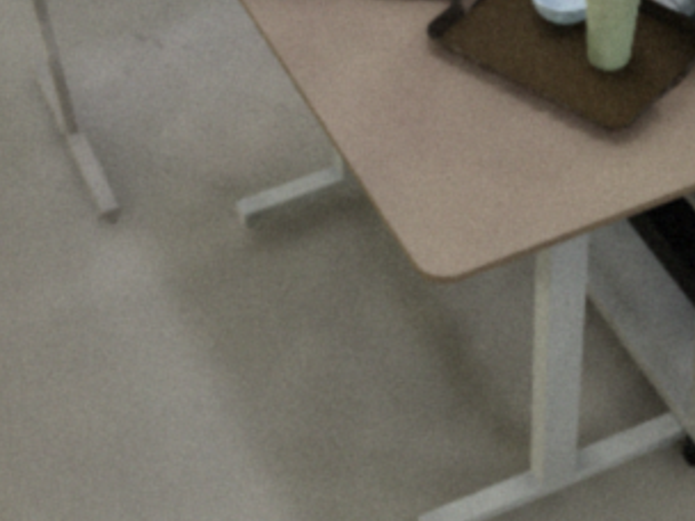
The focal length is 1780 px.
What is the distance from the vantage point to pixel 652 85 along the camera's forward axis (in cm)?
280.2

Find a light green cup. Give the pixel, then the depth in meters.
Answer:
(606, 7), 2.724 meters

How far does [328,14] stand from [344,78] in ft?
0.527

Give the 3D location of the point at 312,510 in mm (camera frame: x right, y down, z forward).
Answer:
(-68, 477, 3390)

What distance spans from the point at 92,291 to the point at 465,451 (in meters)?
0.898

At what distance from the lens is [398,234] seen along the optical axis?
8.627 ft

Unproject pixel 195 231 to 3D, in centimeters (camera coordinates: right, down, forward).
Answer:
(-33.2, -6.2, 390.0)

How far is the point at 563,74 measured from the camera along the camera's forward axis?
283.2cm

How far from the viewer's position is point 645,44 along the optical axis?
2866 millimetres

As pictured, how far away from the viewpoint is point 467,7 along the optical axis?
2.959 m

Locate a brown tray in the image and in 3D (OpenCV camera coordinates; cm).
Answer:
(613,97), at (41.4, -25.4, 279.0)

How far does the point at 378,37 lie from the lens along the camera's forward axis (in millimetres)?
2924

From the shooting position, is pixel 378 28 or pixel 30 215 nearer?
pixel 378 28

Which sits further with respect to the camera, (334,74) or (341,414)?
(341,414)

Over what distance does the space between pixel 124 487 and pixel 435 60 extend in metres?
1.115

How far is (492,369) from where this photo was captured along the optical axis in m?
3.593

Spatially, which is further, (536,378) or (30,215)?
(30,215)

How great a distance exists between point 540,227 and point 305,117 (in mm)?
1572

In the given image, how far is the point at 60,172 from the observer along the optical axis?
405.0 centimetres
